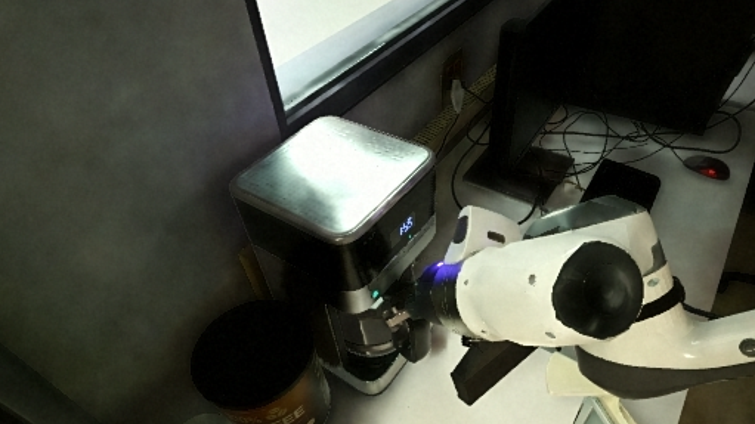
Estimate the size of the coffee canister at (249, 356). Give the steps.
Real size: about 16.3 cm
Endpoints: (195, 384), (310, 326)
Apparent size = sqrt((310 - 195)^2 + (384 - 326)^2) = 129 px
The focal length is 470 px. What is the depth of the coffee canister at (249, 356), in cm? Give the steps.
Depth = focal length * real size / apparent size = 470 * 16.3 / 129 = 59.4 cm
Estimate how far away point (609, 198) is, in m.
0.40
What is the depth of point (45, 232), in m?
0.47
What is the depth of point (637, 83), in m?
1.41
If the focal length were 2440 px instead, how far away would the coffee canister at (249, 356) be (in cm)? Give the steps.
Depth = focal length * real size / apparent size = 2440 * 16.3 / 129 = 308.3 cm
